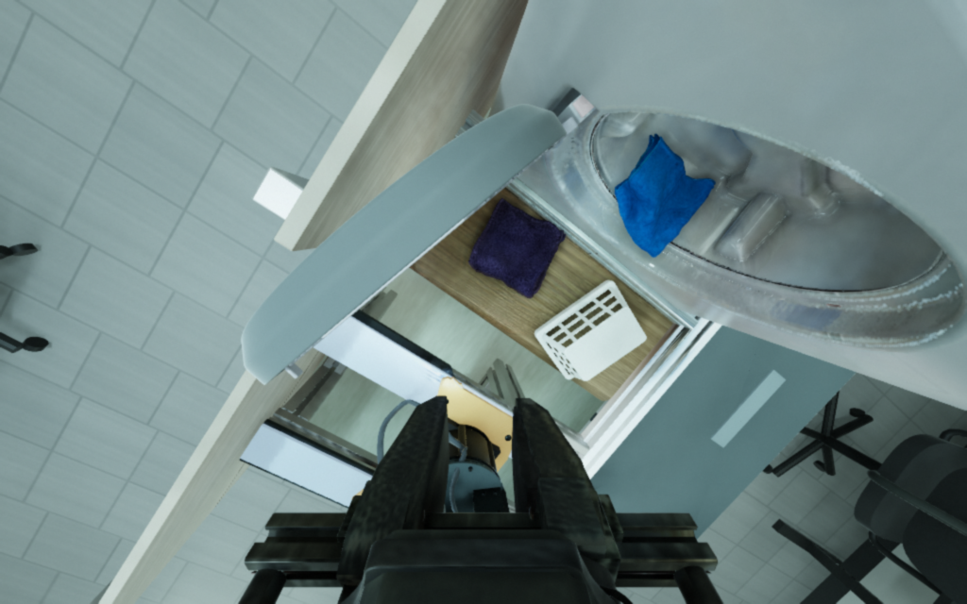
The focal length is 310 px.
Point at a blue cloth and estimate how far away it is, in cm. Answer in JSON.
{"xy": [653, 190], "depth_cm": 31.0}
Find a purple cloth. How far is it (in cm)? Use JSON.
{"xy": [524, 264], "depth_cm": 44.3}
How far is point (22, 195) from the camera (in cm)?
108.3
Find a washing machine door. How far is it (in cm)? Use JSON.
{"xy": [373, 249], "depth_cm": 10.4}
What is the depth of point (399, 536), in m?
0.041
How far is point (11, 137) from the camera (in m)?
1.042
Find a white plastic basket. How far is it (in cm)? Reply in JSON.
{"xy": [615, 330], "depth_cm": 42.5}
